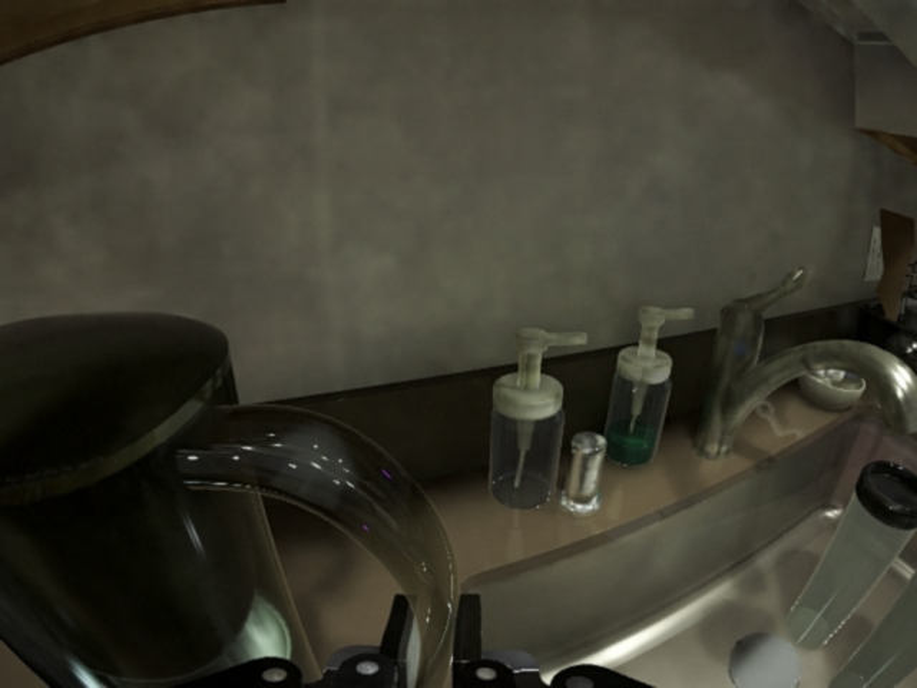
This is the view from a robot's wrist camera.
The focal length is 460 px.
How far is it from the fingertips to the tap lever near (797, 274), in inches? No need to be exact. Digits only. 16
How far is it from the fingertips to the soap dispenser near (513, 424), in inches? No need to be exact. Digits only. 10
